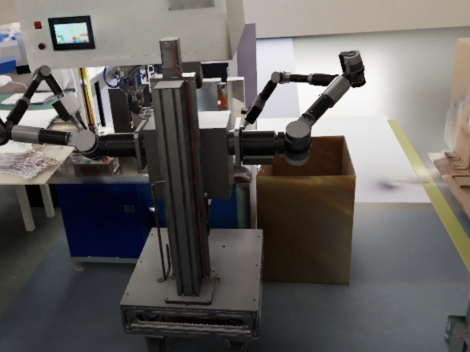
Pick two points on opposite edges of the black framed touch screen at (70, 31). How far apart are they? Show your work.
Real size ≈ 13.9 cm
Endpoints: (70, 16), (72, 49)
Size in the image = sqrt((72 - 70)^2 + (49 - 16)^2) = 33 px
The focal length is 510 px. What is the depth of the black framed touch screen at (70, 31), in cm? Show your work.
Depth = focal length * real size / size in the image = 510 * 13.9 / 33 = 214.8 cm
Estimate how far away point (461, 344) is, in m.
1.943
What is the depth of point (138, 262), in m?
2.082
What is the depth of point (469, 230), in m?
2.738
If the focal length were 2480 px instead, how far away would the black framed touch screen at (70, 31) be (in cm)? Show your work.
Depth = focal length * real size / size in the image = 2480 * 13.9 / 33 = 1044.6 cm
